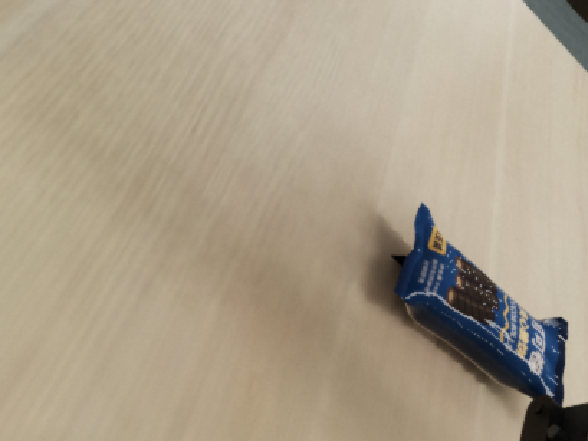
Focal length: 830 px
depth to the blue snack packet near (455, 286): 0.415 meters
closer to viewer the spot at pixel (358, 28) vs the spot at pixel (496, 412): The spot at pixel (496, 412)
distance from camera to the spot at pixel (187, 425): 0.303 meters
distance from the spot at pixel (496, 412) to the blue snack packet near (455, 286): 0.074 meters
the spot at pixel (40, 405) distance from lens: 0.270 meters
